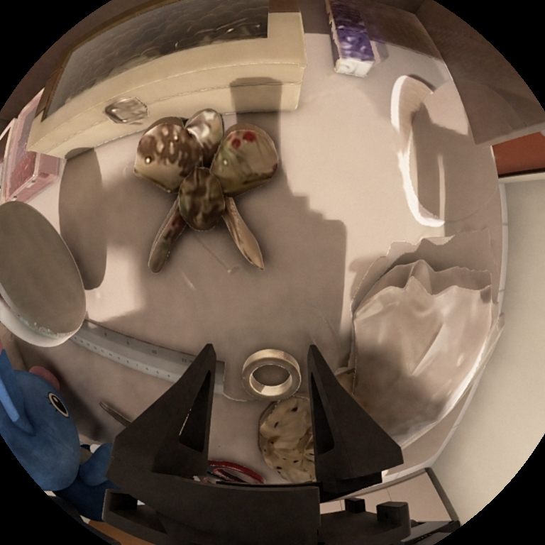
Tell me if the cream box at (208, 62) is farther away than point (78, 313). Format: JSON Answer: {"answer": false}
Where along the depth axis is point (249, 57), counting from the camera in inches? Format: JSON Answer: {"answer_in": 2.5}
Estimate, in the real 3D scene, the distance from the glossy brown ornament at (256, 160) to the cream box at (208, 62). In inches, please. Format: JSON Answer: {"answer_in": 2.4}
